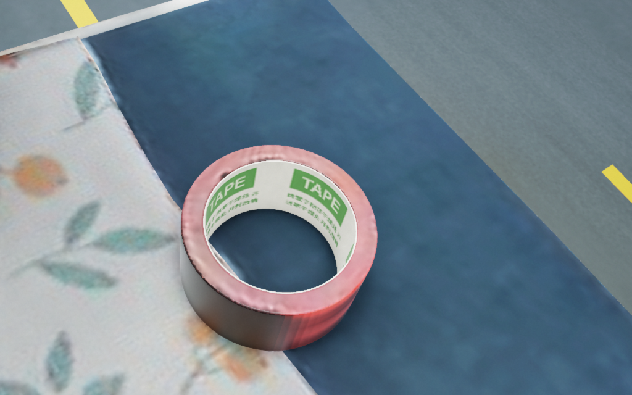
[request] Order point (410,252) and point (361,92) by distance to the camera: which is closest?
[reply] point (410,252)
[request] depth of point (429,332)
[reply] 35.2 centimeters
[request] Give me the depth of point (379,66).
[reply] 46.1 centimeters
